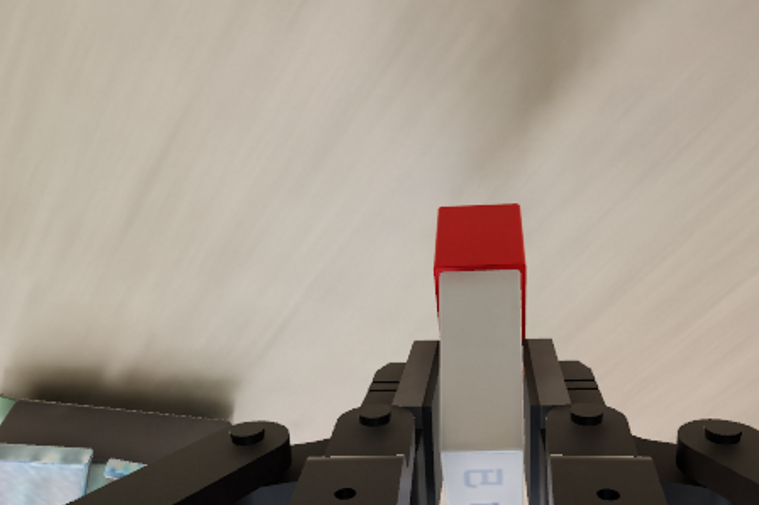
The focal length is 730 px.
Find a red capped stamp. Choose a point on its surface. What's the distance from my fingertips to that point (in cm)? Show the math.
Where the fingertips would meet: pixel (483, 396), depth ≈ 15.0 cm
Red capped stamp: pixel (497, 319), depth ≈ 13.2 cm
Forward = object depth − fingertip depth = 13.2 − 15.0 = -1.8 cm
Right of the fingertips ≈ 0.1 cm
Down from the fingertips ≈ -1.6 cm
Distance = √(forward² + right² + down²) = √((-1.8)² + 0.1² + (-1.6)²) = 2.4 cm
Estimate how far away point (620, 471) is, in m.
0.084
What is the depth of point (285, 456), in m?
0.107
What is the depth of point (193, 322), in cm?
23.7
